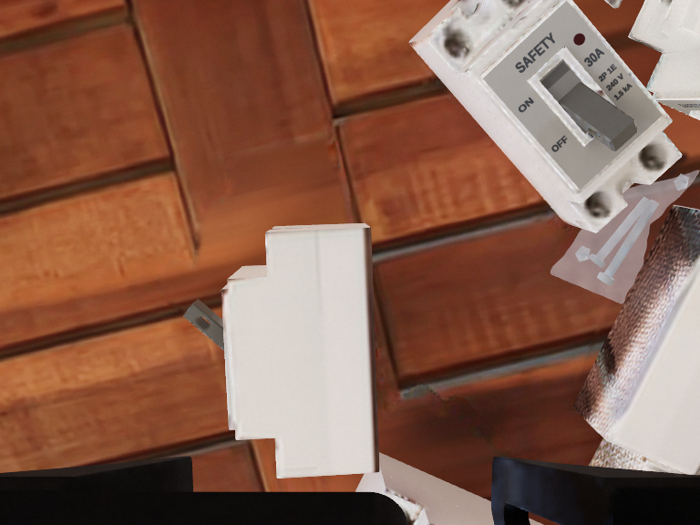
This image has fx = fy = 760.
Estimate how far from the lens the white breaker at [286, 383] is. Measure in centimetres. Looks like 23.8 cm.
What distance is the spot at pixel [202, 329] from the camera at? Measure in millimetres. About 248 mm from the camera.
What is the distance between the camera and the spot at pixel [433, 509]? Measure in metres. 0.249 m from the camera.
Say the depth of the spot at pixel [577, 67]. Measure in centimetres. About 20.9 cm from the camera.
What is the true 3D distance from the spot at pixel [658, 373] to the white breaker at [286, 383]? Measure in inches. The distance is about 4.6 in.
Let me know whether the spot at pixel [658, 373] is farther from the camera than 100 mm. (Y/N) Y
